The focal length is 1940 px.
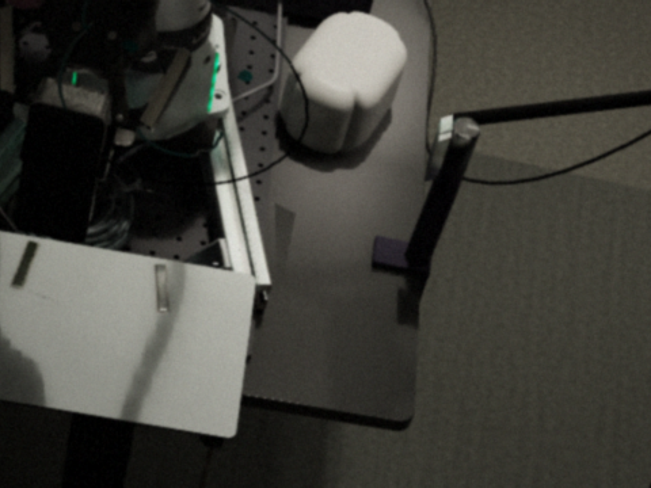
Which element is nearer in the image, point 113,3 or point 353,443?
point 113,3

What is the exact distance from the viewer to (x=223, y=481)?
108.42 inches

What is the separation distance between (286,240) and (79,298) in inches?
10.73

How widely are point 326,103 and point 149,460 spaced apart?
844 mm

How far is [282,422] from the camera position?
284.5 centimetres

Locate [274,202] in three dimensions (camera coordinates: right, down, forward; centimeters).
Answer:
(-5.5, -4.5, 210.1)

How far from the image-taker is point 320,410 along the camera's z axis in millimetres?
1931

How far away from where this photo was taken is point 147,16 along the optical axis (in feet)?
4.457

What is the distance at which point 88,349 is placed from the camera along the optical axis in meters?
1.855

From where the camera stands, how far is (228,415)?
1835 millimetres

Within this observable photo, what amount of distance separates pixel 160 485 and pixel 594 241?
2.947 ft

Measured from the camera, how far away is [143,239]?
6.621 feet

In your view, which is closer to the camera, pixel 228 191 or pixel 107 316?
pixel 107 316

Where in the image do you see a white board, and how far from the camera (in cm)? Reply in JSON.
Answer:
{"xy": [65, 355], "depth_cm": 184.5}

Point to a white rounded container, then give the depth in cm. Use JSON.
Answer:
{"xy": [364, 63], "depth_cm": 212.7}

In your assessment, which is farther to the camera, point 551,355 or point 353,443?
point 551,355

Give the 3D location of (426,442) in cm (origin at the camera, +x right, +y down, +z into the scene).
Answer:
(14.9, 29.3, 286.5)

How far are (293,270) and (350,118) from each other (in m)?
0.192

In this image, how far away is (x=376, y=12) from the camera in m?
2.340
